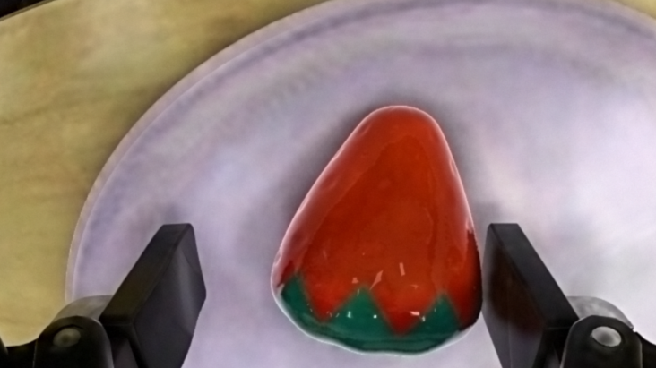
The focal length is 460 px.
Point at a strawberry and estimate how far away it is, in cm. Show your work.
Location: (394, 191)
Edges: (352, 132), (389, 355)
Apparent size = √((389 - 352)² + (355 - 132)²) = 226 px
Real size ≈ 4.5 cm
Depth = focal length · real size / apparent size = 460 · 4.5 / 226 = 9.2 cm
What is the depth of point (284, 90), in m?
0.10
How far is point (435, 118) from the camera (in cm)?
10.8
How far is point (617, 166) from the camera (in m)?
0.11
